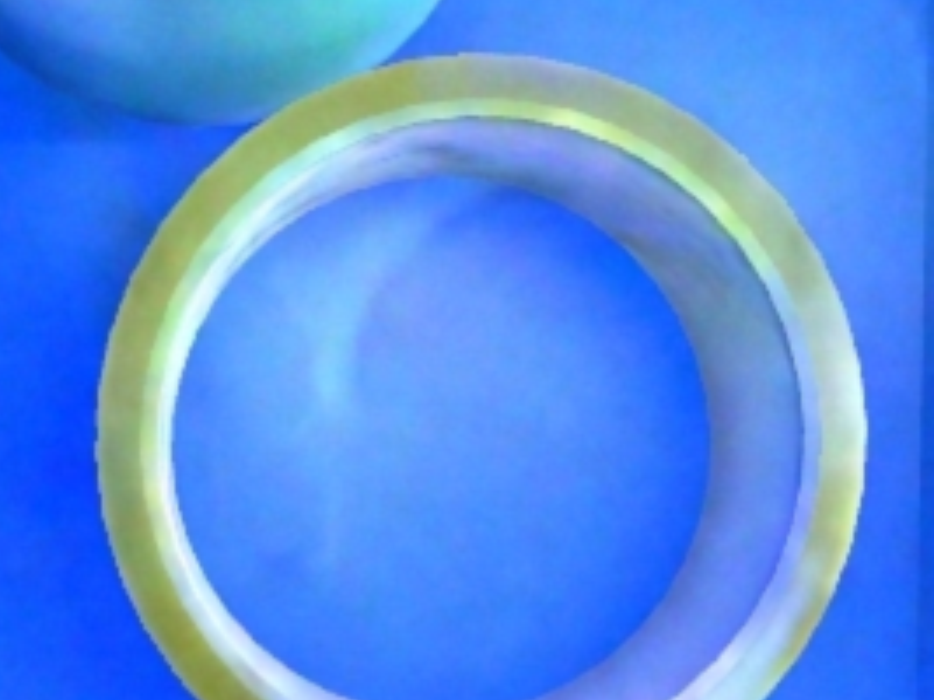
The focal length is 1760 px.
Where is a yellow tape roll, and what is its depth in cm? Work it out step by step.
Location: (725, 617)
Endpoints: (143, 255), (824, 610)
Apparent span = sqrt((824 - 143)^2 + (610 - 255)^2) = 768 px
True span ≈ 9.0 cm
Distance = focal length * true span / apparent span = 1760 * 9.0 / 768 = 20.6 cm
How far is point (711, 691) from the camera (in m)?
0.206
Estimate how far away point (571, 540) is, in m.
0.246
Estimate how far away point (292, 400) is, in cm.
24.6
